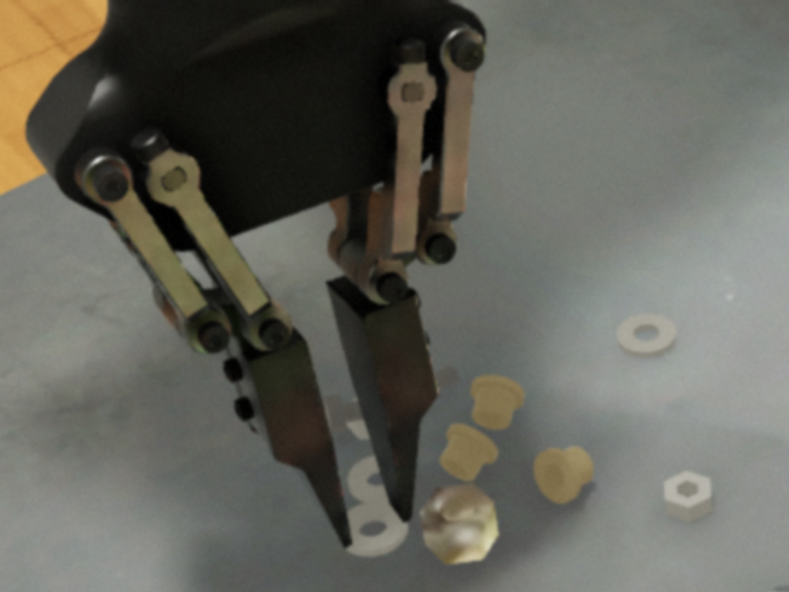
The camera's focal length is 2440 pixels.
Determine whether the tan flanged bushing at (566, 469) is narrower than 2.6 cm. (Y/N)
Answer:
Y
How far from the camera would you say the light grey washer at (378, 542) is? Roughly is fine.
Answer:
Maybe 55 cm.
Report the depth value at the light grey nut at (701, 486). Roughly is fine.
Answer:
About 60 cm.
